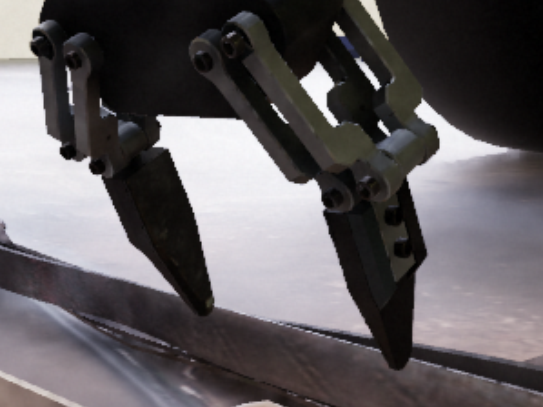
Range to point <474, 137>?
Looks like 125.4 cm.
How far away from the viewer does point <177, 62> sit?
It's about 25.6 cm away.
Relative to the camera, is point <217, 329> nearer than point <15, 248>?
yes
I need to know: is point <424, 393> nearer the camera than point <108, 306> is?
yes
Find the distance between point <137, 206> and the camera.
Approximately 31.3 cm.
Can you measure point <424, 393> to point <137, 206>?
It's about 11.9 cm.
